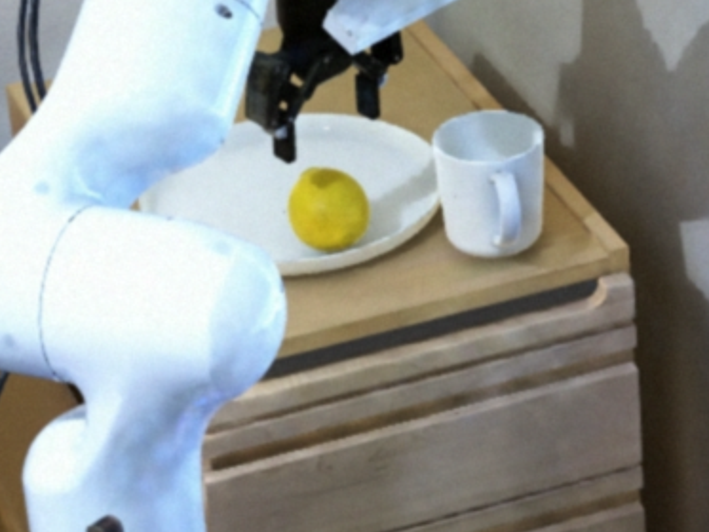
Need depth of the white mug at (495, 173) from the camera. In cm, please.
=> 290 centimetres
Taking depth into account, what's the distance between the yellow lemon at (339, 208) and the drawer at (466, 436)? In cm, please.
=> 22 centimetres
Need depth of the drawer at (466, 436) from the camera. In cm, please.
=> 296 centimetres
